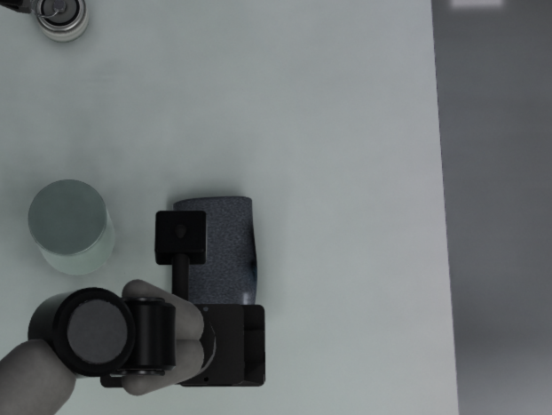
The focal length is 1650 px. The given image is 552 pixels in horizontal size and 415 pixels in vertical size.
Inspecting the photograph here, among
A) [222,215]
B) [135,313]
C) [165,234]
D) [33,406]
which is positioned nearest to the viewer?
[33,406]

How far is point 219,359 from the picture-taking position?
1.341m

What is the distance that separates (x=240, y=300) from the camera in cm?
156.2

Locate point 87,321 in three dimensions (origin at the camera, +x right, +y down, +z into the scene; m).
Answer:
(-0.133, 0.080, 1.167)

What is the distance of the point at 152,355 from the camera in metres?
1.218

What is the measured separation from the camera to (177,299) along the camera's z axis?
1270mm

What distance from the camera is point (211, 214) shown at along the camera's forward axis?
1577mm

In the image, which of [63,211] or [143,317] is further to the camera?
[63,211]

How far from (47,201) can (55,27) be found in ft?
0.742

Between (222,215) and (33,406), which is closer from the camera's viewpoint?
(33,406)

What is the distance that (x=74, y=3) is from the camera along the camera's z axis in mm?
1643

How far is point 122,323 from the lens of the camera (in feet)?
3.870

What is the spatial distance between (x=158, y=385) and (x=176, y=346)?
1.46 inches

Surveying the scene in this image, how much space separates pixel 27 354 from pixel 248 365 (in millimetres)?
253

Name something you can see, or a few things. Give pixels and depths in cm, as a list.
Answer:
- green metal bottle (60,226): 148.8 cm

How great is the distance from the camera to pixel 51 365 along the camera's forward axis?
1.157m

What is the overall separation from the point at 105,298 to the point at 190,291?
0.382 meters

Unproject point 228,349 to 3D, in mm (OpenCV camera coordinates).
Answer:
(-39, 116, 1343)
